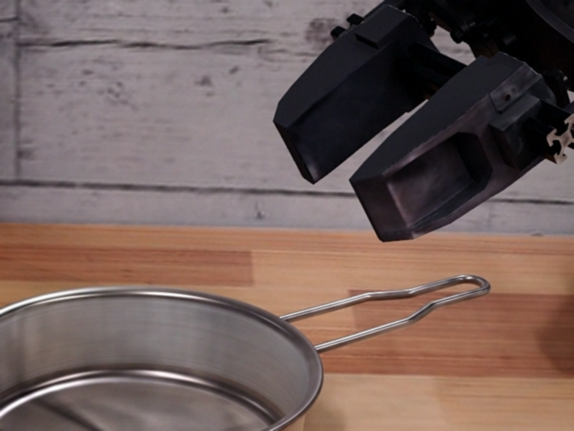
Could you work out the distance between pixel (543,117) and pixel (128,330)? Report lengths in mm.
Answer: 137
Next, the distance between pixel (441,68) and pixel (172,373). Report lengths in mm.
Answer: 116
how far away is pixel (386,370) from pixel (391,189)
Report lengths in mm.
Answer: 95
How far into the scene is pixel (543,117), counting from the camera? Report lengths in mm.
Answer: 456
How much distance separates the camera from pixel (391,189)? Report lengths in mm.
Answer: 455
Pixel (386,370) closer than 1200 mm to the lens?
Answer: yes
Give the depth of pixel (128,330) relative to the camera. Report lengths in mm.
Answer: 516
